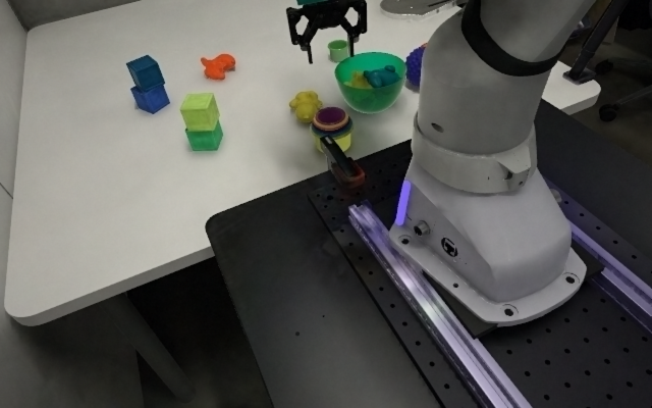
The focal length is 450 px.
The depth of the chair at [610, 112] is 1.793m.
The light green block at [198, 118] lies at roughly 0.859m from the camera.
For the dark green block at [212, 142] versus the red orange toy at [213, 70], closer to the camera is the dark green block.
Looking at the point at [91, 101] and the small bowl at [330, 114], what sits nearer the lens is the small bowl at [330, 114].
The scene depth at the dark blue block at [143, 71] is 0.978m.
The point at [170, 224] lies at roughly 0.786m from the camera.
Judging by eye, the point at [378, 346] is 0.484m from the camera.
Looking through the camera, the point at [540, 295] is about 0.453m away.
